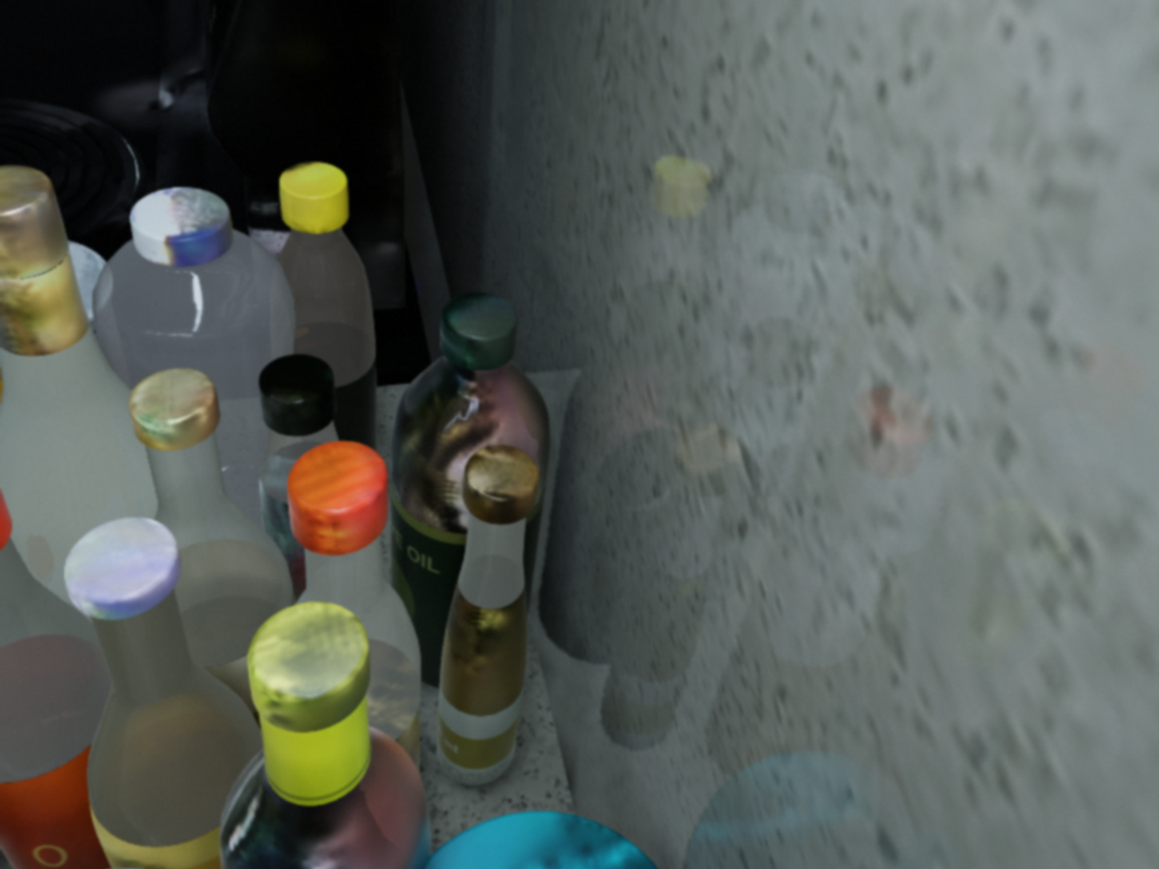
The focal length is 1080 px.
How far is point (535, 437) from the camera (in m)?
0.46
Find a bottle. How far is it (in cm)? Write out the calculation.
Position in the image: (489, 702)
Edge pixels: (449, 611), (526, 618)
Apparent size = √((526 − 449)² + (618 − 611)²) = 77 px
Real size ≈ 3.2 cm
Distance = focal length × real size ÷ apparent size = 1080 × 3.2 ÷ 77 = 44.9 cm
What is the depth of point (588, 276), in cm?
41.7
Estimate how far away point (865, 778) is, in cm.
23.0
